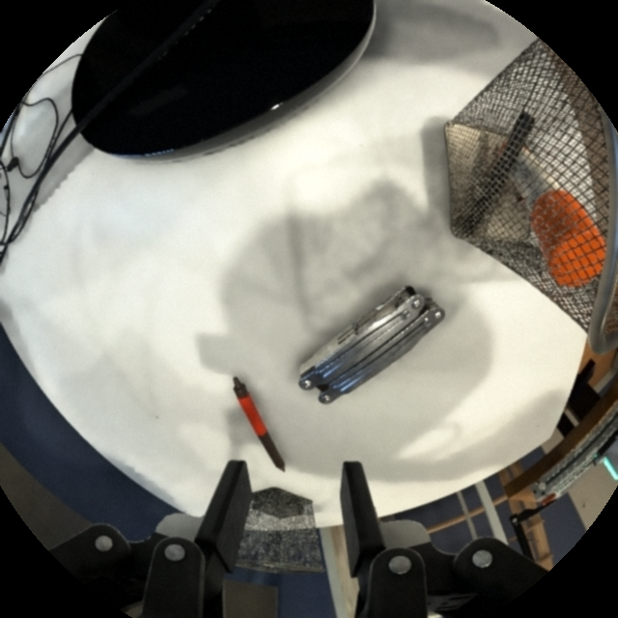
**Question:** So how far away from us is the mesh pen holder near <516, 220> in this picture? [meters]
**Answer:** Around 0.113m

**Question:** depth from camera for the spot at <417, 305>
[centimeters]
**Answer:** Around 12.2cm

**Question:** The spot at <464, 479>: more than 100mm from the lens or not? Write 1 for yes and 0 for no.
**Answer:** 1

